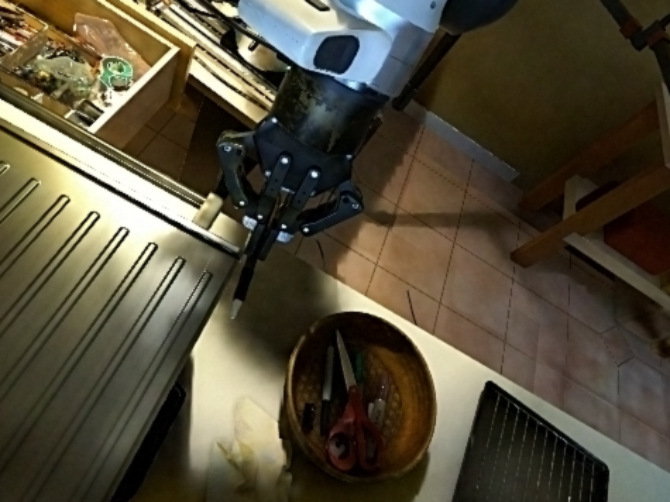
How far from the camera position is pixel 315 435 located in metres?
0.69

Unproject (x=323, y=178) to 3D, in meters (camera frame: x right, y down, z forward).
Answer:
(-0.009, -0.058, 0.389)

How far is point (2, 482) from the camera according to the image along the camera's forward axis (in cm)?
33.0

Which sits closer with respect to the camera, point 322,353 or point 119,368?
point 119,368

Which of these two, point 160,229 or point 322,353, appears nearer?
point 160,229

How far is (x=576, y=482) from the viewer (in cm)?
86.5

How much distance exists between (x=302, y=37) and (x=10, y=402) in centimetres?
32.9

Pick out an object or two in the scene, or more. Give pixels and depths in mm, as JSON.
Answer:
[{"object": "shallow brown bowl", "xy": [366, 330], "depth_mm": 792}, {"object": "crumpled whitish sheet", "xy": [253, 485], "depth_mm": 626}]

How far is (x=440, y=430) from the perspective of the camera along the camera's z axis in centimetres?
79.4

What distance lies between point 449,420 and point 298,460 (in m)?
0.28

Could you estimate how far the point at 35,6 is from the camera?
3.408 feet

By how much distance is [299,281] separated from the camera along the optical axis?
31.70 inches

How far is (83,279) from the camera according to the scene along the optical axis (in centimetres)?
41.3

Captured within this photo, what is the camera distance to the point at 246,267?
424mm

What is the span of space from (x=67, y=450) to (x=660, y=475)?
109.9 cm

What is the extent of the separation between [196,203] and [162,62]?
606 millimetres

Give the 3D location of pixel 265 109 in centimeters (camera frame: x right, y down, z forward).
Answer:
(-16.4, -33.7, 114.9)

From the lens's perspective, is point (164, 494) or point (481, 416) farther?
point (481, 416)
